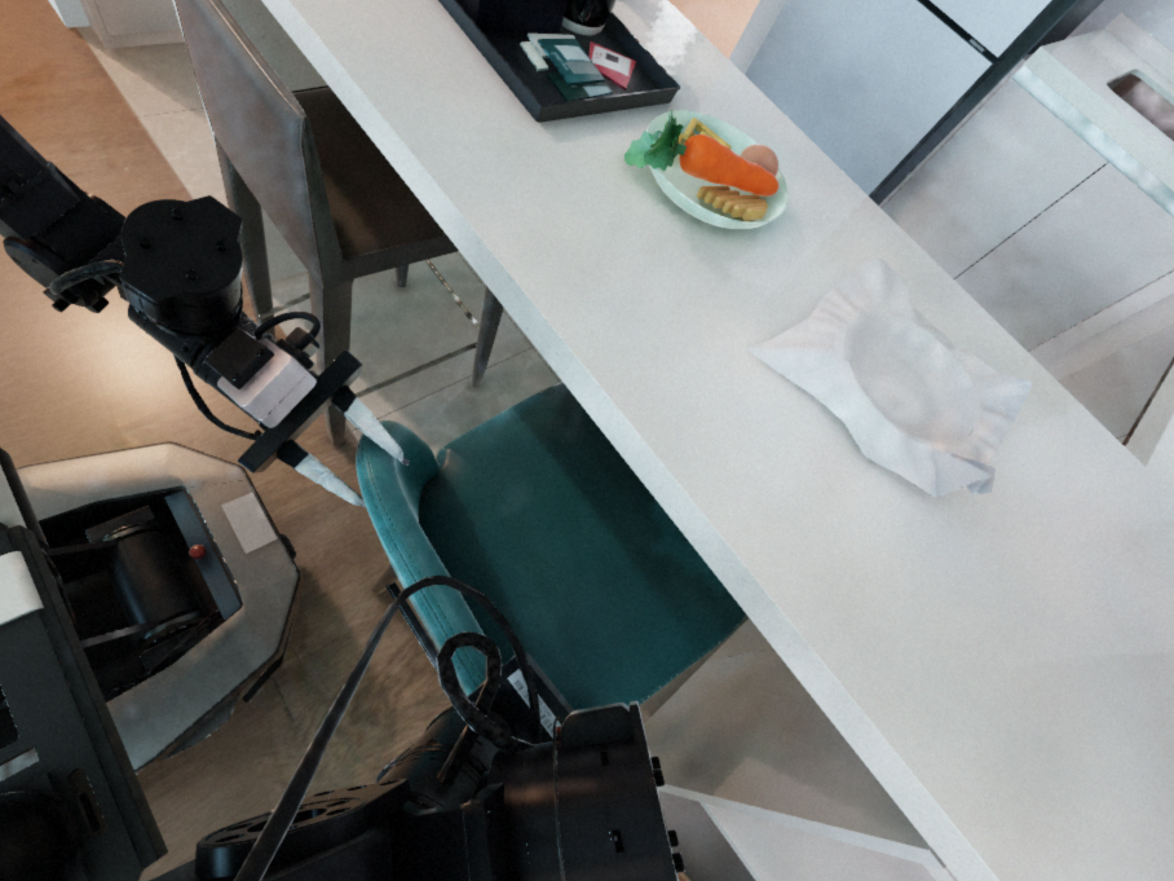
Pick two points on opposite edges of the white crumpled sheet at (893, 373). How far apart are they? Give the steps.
Actual size ≈ 23.7 cm
Endpoints: (815, 309), (992, 456)
Size in pixels = √((992 − 815)² + (456 − 309)²) = 230 px
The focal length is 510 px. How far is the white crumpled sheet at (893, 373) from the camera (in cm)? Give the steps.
Distance from the camera = focal length × actual size / size in pixels = 510 × 23.7 / 230 = 52.6 cm
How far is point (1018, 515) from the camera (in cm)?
55.1
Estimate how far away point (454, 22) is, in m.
0.641
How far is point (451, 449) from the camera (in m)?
0.671
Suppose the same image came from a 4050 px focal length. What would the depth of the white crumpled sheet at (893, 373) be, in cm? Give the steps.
Distance from the camera = focal length × actual size / size in pixels = 4050 × 23.7 / 230 = 417.3 cm
